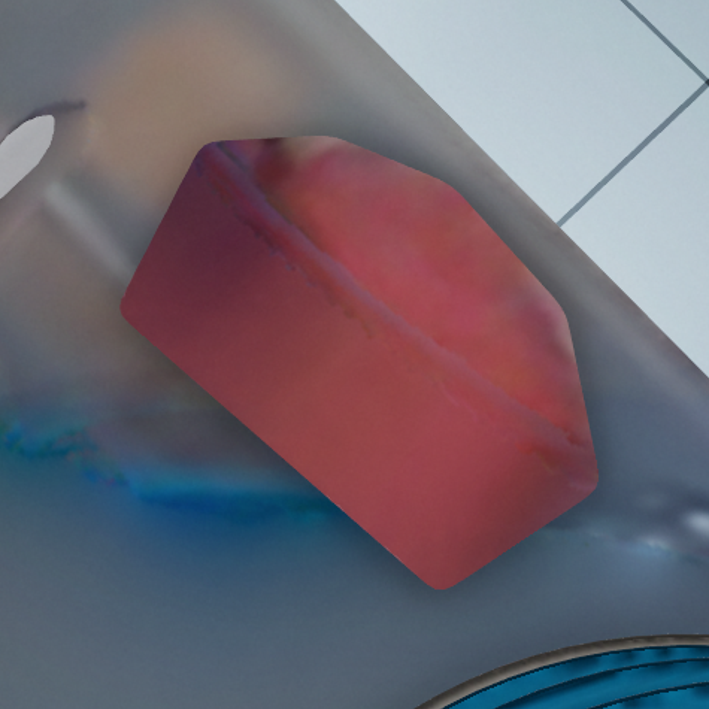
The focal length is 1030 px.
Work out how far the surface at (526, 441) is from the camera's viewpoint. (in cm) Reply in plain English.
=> Looks like 26.8 cm.
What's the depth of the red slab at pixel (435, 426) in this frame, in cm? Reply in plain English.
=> About 26.4 cm.
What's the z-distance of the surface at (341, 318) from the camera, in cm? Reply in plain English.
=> About 26.6 cm.
